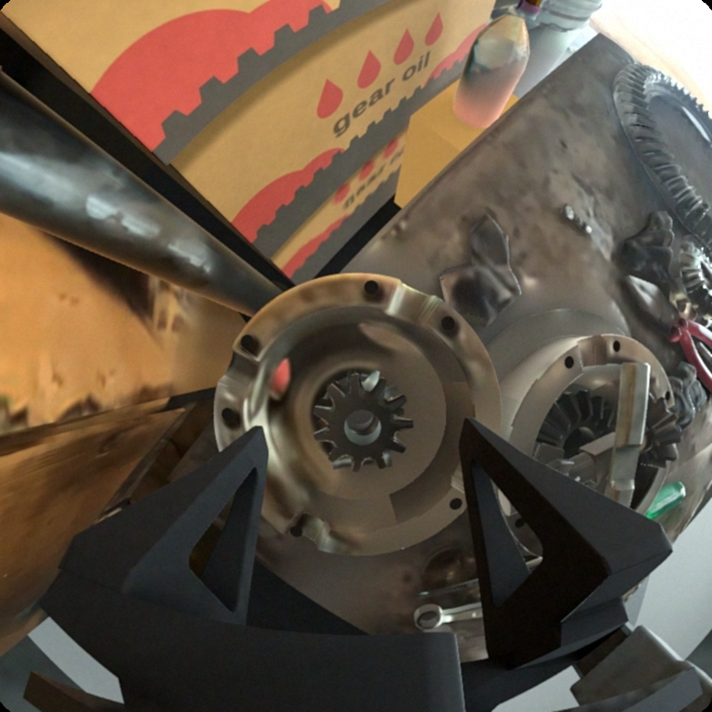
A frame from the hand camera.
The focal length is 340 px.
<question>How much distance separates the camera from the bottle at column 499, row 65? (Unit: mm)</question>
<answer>358</answer>
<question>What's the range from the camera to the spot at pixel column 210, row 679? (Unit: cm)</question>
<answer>2.9</answer>
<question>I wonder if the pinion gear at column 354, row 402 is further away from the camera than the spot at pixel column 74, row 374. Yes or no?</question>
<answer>No</answer>
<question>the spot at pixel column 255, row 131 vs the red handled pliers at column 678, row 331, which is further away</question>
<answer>spot at pixel column 255, row 131</answer>
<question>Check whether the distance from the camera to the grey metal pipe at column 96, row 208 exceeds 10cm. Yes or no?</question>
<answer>Yes</answer>
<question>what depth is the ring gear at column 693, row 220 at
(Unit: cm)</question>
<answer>23.0</answer>
